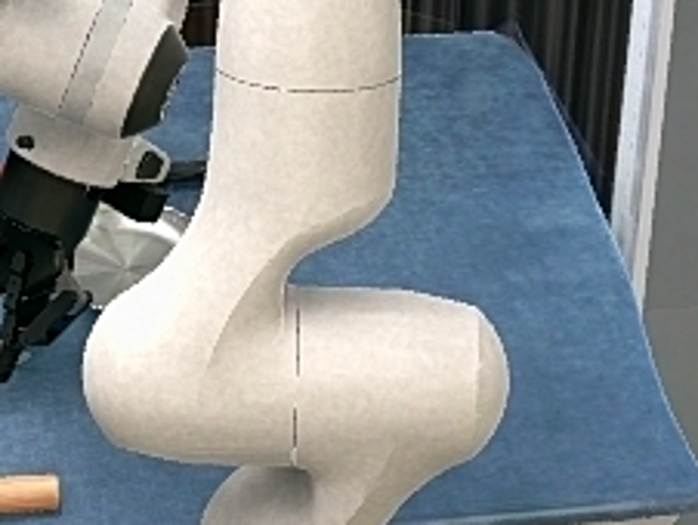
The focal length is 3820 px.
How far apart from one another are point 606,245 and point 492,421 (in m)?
0.703

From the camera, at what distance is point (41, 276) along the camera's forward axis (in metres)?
2.756

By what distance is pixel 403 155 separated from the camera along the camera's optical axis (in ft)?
10.063

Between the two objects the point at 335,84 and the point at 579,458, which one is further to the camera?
the point at 579,458

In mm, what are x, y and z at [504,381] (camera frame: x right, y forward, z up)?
(94, 2309, -72)

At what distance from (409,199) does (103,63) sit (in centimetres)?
47.5

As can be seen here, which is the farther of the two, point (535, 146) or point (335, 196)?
point (535, 146)

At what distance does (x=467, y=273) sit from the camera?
9.686 ft

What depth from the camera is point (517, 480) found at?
2766 millimetres

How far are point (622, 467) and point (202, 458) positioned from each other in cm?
56.0

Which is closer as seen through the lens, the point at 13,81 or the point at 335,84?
the point at 335,84

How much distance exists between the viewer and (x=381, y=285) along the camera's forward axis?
9.630 ft

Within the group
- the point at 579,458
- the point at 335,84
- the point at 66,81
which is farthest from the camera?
the point at 579,458

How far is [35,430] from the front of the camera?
9.129 feet

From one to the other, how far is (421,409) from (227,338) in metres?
0.124

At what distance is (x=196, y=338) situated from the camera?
7.426 ft

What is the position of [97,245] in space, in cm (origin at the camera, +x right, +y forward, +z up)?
(-19.5, 295.5, 1.3)

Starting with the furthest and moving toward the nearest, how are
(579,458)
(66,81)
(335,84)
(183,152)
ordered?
1. (183,152)
2. (579,458)
3. (66,81)
4. (335,84)

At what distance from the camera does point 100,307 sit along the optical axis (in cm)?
287.4

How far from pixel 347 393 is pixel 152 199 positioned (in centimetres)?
55.2

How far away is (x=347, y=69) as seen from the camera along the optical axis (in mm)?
2215

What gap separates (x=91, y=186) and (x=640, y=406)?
0.441m

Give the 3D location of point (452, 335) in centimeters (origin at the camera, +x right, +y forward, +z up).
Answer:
(6.2, 228.8, -4.3)
